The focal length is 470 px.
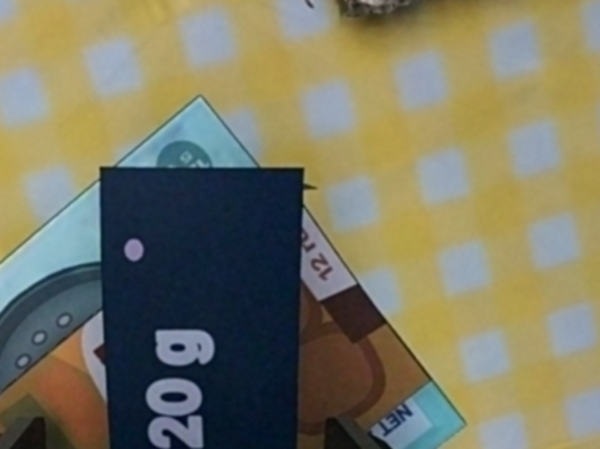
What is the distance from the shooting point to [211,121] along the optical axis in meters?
0.170

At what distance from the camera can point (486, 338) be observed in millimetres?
305

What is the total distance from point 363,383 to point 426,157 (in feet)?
0.567

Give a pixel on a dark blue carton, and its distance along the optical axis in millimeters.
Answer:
[207,397], 109 millimeters

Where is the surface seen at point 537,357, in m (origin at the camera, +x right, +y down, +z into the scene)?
(0.134, 0.085, 0.313)

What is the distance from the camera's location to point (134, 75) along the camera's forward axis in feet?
0.839

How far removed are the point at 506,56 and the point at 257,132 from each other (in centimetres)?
14.5

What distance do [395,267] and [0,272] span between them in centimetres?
21.5

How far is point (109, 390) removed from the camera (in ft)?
0.337

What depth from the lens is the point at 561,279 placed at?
1.040ft

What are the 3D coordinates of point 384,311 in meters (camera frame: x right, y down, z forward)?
(0.044, 0.055, 0.290)

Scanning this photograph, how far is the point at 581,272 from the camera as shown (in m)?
0.320

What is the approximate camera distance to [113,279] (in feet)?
0.343

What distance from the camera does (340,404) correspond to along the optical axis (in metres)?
0.154
